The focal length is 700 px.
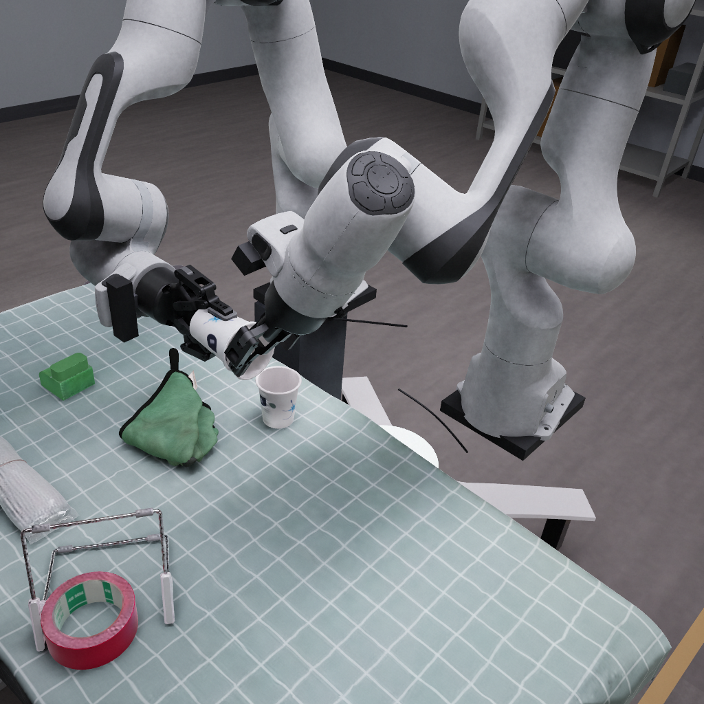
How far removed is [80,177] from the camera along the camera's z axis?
949 mm

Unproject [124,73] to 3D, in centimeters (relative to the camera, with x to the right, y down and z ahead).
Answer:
(-30.7, -37.7, 94.9)

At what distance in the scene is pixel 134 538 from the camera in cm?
96.1

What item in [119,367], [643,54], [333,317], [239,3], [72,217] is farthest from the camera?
[333,317]

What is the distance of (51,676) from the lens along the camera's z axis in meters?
0.793

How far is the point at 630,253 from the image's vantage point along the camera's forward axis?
3.101 feet

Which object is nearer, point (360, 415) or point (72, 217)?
point (72, 217)

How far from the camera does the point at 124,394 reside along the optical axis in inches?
47.54

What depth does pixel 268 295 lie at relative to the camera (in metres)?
0.793

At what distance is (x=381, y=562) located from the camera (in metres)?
0.952

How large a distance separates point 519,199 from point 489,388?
1.007ft

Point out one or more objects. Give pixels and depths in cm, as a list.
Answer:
- paper cup (205, 325): 94.2 cm
- silver metal frame stand (168, 589): 83.8 cm
- green toy block (69, 384): 117.7 cm
- red tape roll (84, 655): 78.7 cm
- crumpled green towel (167, 411): 110.3 cm

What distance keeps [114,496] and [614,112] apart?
866mm

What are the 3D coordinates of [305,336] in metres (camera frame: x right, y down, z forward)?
(-0.095, -0.032, 1.432)

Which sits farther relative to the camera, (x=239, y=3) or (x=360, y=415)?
(x=360, y=415)

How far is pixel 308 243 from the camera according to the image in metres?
0.694

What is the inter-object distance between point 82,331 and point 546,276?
870mm

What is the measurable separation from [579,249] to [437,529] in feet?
1.432
